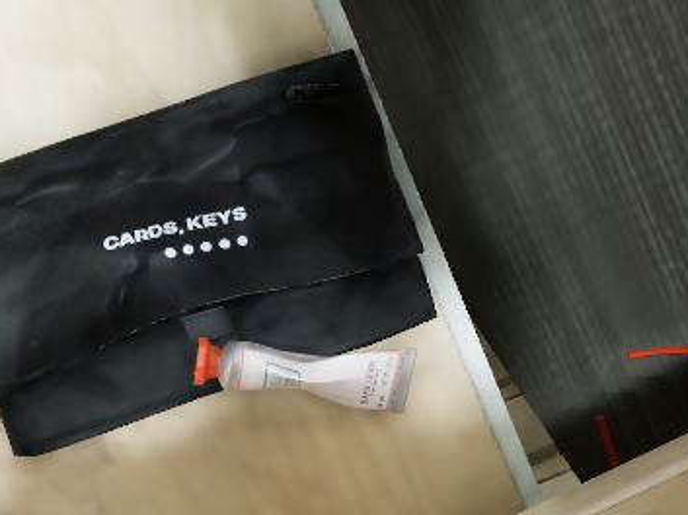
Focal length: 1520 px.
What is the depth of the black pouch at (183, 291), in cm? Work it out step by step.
Actual size ≈ 10.6 cm
Opposite edges: (126, 119), (217, 392)
Size in the image = sqrt((217 - 126)^2 + (392 - 119)^2) = 288 px
Depth = focal length * actual size / size in the image = 1520 * 10.6 / 288 = 55.9 cm
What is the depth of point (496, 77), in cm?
122.7
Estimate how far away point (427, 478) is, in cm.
59.8
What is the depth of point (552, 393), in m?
1.312
